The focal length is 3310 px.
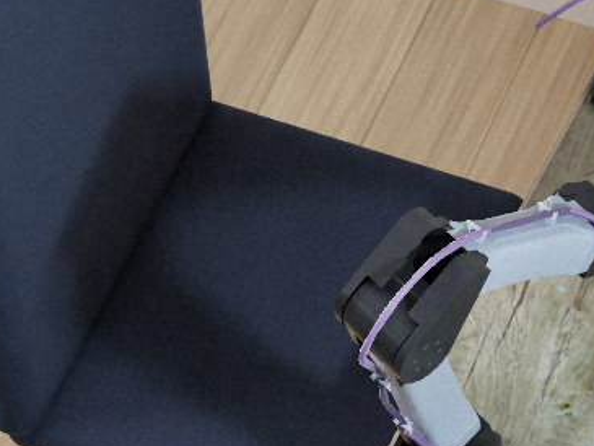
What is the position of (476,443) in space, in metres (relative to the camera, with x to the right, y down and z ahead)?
(0.167, 0.206, 3.091)

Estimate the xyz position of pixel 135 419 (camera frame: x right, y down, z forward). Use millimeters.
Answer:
(-177, 215, 3620)

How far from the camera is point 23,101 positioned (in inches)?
129.27

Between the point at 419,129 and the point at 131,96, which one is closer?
the point at 131,96

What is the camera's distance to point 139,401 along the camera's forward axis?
11.919 feet

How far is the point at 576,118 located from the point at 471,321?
0.279m

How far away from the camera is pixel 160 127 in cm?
371.5

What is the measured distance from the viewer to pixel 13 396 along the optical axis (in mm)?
3568

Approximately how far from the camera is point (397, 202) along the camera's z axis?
3770 mm

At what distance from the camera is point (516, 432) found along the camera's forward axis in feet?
10.696

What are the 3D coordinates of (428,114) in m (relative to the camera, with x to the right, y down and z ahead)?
(0.176, -0.144, 4.416)

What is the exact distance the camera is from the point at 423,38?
449.1cm

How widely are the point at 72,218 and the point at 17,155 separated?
22.8 centimetres

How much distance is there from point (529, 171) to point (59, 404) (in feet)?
3.130

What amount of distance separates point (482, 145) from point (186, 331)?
0.821 meters

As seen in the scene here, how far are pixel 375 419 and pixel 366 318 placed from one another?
0.741 m

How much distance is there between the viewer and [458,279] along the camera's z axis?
284.2cm

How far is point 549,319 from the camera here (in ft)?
10.940

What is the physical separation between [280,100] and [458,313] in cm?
160.8
